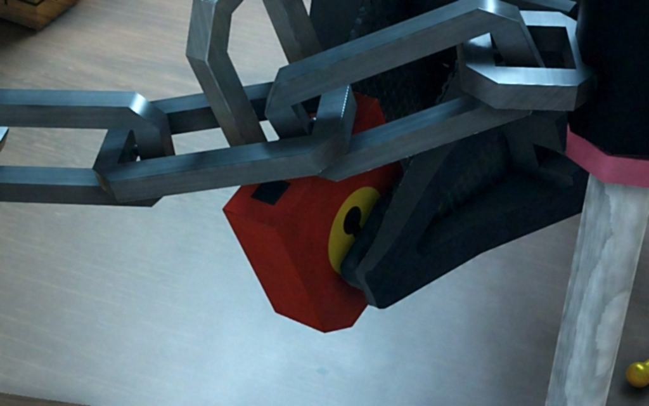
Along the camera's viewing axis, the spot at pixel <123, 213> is 21 inches out.
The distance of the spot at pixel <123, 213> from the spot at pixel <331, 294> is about 8 inches.
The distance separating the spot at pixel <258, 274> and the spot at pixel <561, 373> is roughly 3 inches.
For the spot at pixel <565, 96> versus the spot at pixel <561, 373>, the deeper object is the spot at pixel <561, 373>.
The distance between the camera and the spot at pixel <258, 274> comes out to 14 inches.
